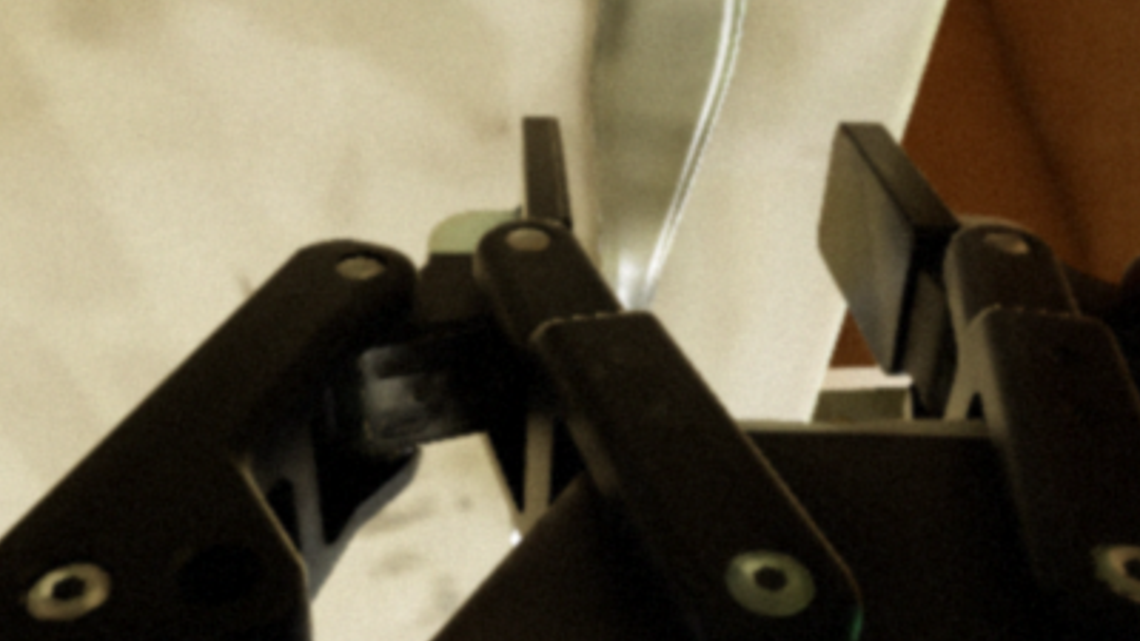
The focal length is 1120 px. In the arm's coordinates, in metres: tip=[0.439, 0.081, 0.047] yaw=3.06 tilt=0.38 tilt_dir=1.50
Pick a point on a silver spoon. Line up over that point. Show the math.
Silver spoon: at (688, 66)
Going straight down, the gripper lands at: (685, 118)
Offset right in the picture ≈ -0.001 m
Offset up in the picture ≈ 0.011 m
Picture right, in the arm's axes = (cos(yaw), sin(yaw)) = (cos(3.06), sin(3.06)) = (-0.997, 0.082)
Picture up, in the arm's axes = (-sin(yaw), cos(yaw)) = (-0.082, -0.997)
Move = offset right × picture right + offset up × picture up = -0.001 × (-0.997, 0.082) + 0.011 × (-0.082, -0.997) = (0.000, -0.011) m
Target = tip + move = (0.439, 0.081) + (0.000, -0.011) = (0.439, 0.070) m
Distance to move = √(0.000² + (-0.011)²) = 0.011 m
Lined up already (within 0.02 m)? 0.011 < 0.02, so yes
